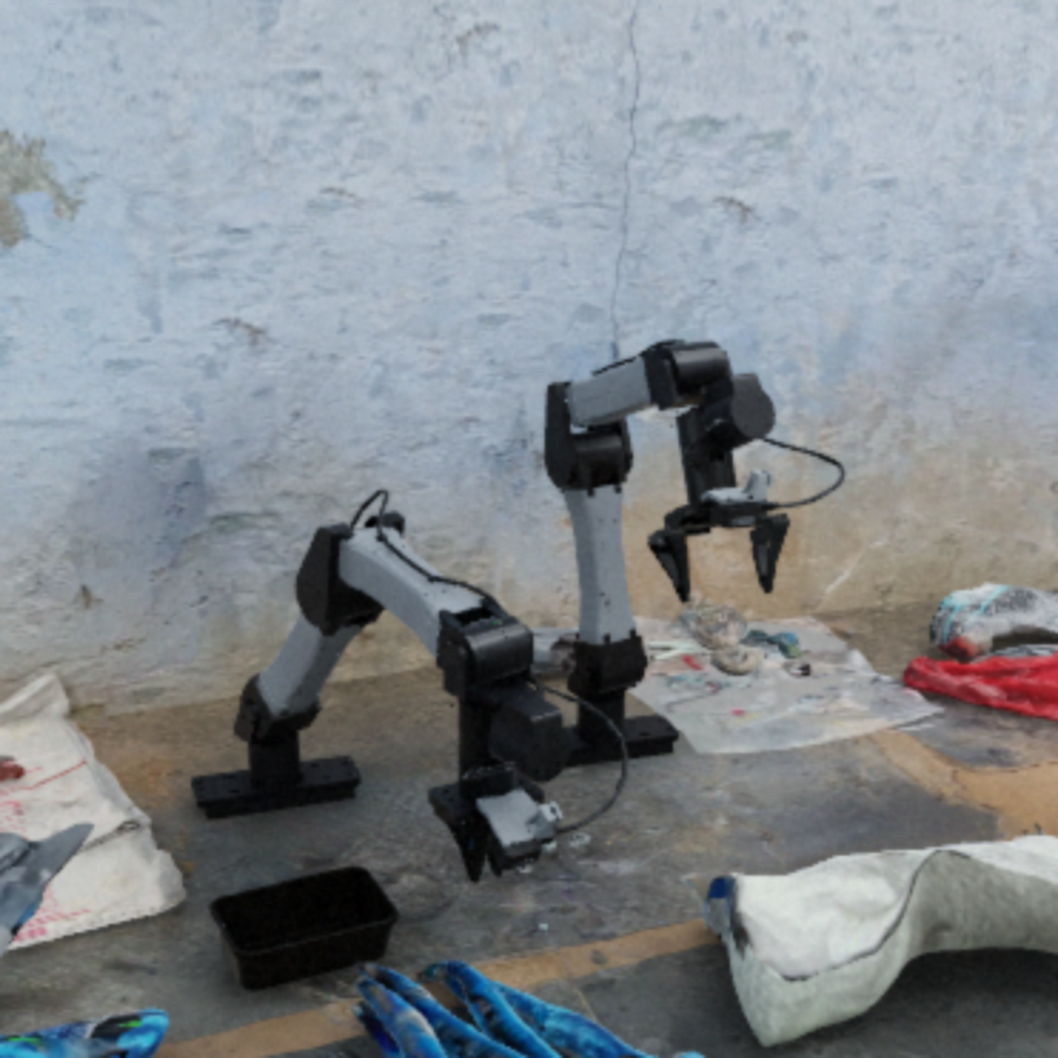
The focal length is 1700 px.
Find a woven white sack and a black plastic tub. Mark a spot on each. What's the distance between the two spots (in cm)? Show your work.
Woven white sack: at (825, 936), depth ≈ 163.0 cm
Black plastic tub: at (340, 916), depth ≈ 180.4 cm
Difference in the image plane ≈ 49.6 cm
Depth difference = 180.4 − 163.0 = 17.4 cm
Distance = √(difference in the image plane² + depth difference²) = √(49.6² + 17.4²) = 52.6 cm
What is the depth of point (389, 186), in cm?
216.8
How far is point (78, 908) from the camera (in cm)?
183.7
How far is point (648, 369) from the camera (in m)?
1.882
